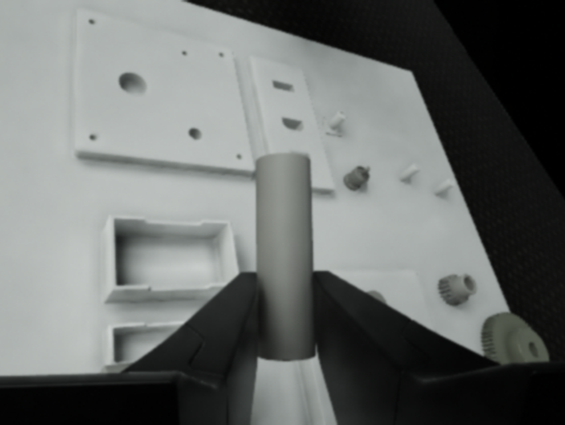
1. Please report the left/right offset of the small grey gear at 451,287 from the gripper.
Maybe 142 mm right.
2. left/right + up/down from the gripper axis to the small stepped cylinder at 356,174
It's 72 mm right and 22 mm down.
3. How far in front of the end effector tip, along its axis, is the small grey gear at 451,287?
I'd say 184 mm.
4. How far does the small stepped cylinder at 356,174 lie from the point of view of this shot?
That's 323 mm.
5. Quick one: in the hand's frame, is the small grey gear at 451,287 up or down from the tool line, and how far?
Move 103 mm down.
